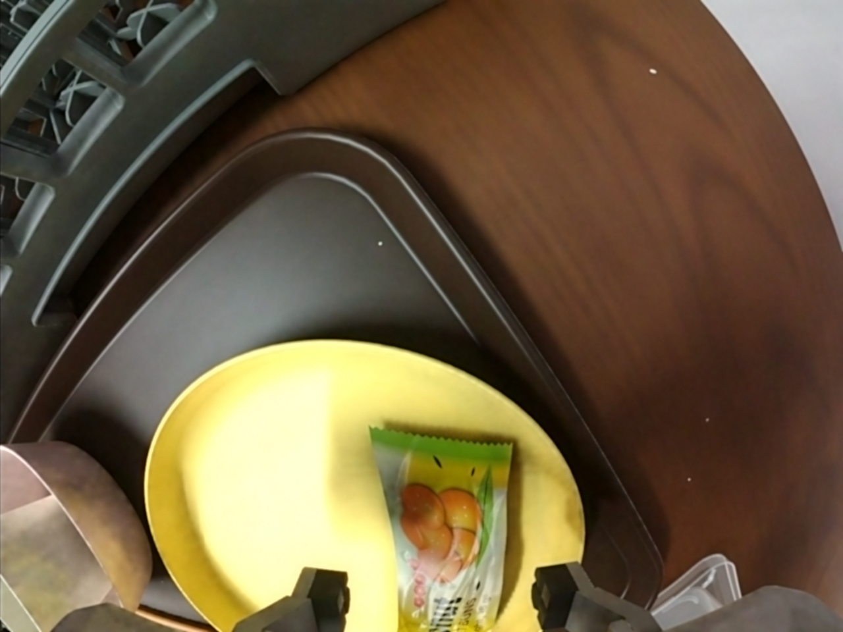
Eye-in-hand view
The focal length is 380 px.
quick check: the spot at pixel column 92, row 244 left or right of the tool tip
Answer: Left, no doubt.
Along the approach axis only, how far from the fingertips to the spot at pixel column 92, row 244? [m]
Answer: About 0.034 m, forward only.
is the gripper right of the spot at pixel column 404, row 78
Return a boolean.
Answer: True
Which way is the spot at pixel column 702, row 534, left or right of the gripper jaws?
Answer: Going by the photo, right.
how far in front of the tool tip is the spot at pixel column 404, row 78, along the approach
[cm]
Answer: Around 4.3 cm to go.
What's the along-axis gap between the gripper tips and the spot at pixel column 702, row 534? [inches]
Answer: 1.7 in.
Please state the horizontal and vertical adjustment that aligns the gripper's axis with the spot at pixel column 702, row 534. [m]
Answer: The gripper should go 0.154 m right and 0.038 m down.
